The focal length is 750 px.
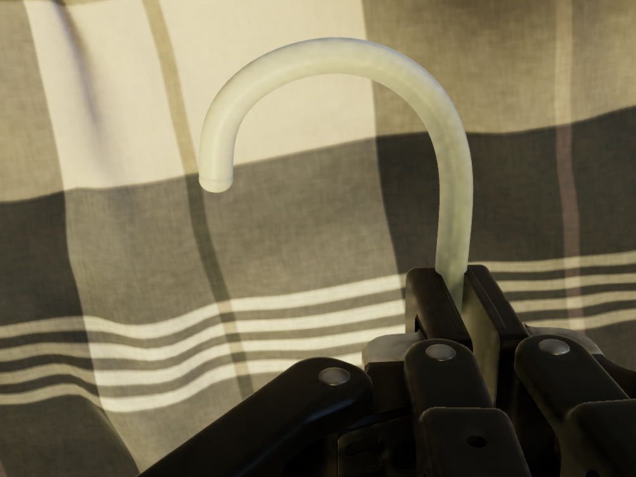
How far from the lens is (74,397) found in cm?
33.1

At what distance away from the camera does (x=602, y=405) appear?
0.323 feet

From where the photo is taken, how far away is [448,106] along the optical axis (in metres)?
0.14

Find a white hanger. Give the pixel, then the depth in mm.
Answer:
[437,124], 144 mm

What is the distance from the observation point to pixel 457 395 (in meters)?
0.11

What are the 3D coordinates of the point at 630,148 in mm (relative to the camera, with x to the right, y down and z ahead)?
(129, -37, 307)

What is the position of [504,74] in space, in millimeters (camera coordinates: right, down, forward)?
(72, -63, 286)

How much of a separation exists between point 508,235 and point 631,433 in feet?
0.74

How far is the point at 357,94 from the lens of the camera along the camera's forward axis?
301 mm

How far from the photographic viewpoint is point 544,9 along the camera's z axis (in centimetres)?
27.5

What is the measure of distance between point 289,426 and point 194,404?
0.777ft

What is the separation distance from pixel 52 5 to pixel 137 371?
0.494 ft

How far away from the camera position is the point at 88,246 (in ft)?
0.98

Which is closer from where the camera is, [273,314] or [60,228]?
[60,228]

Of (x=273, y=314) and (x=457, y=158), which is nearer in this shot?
(x=457, y=158)

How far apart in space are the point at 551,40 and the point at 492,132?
40 mm

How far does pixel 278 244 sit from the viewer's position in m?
0.31

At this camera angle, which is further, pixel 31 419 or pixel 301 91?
pixel 31 419
